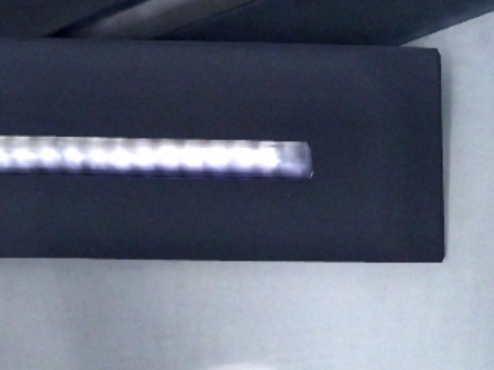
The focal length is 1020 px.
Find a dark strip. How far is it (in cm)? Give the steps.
Pixel: (212, 181)
Endpoints: (150, 259), (153, 40)
Apparent size = √((153 − 150)² + (259 − 40)²) = 219 px
Actual size ≈ 3.6 cm
Depth = focal length × actual size ÷ apparent size = 1020 × 3.6 ÷ 219 = 16.8 cm
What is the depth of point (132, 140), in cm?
16.0
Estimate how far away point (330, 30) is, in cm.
15.3
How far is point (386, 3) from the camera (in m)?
0.150
